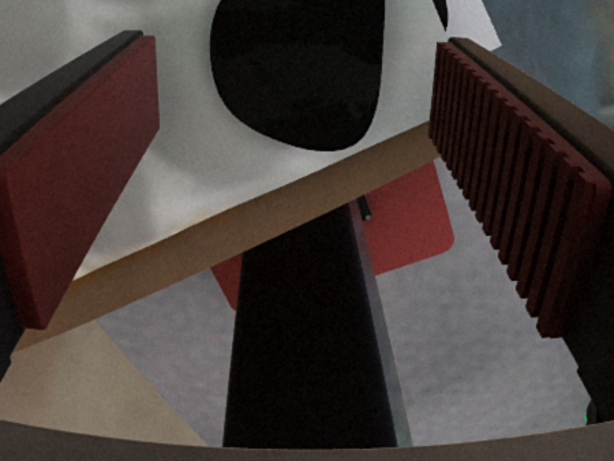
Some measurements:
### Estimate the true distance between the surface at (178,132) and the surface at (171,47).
about 1.0 in

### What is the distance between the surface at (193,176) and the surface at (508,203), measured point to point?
about 4.2 in

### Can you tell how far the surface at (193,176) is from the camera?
about 6.5 in

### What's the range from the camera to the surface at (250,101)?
about 5.9 in

